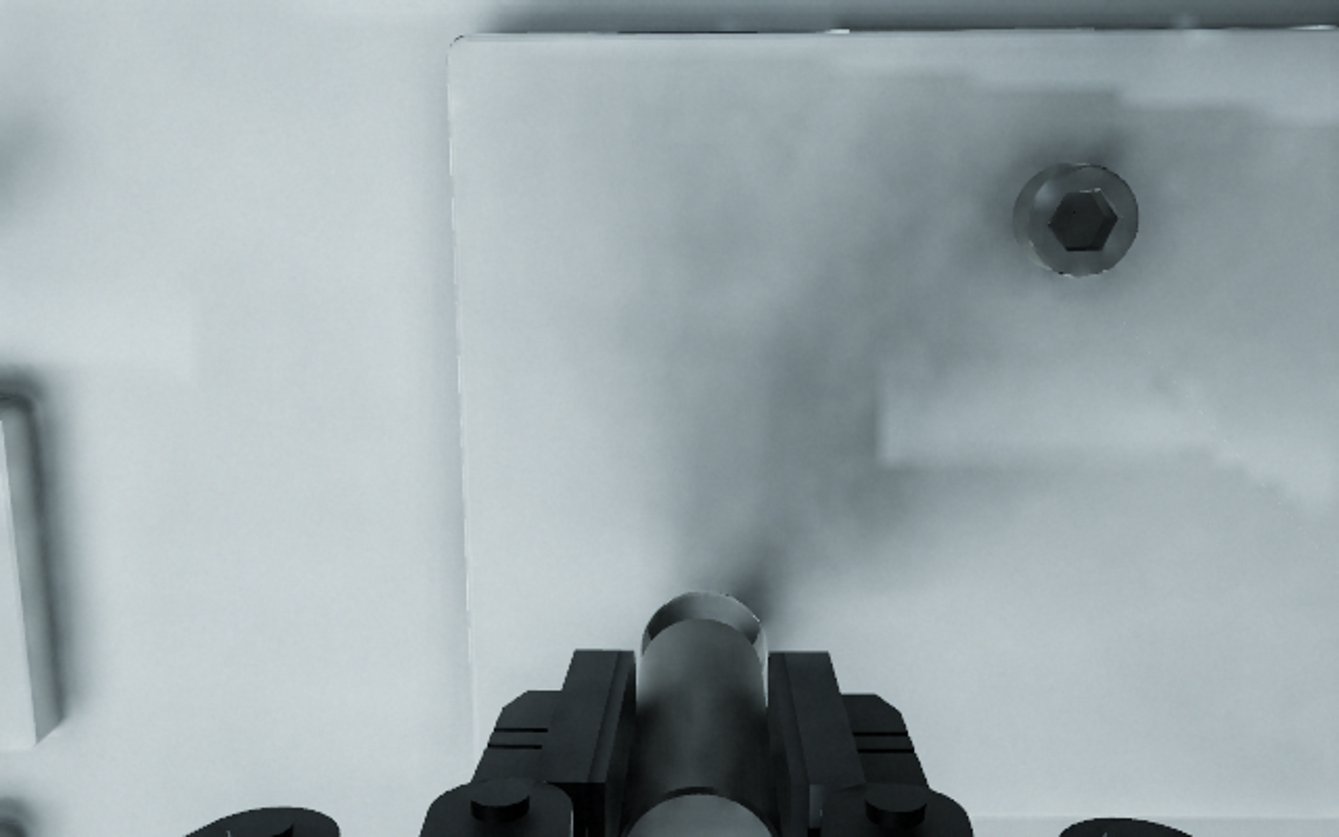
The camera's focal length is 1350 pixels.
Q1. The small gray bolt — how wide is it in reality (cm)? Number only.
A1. 1.4

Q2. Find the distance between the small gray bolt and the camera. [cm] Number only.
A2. 16.1

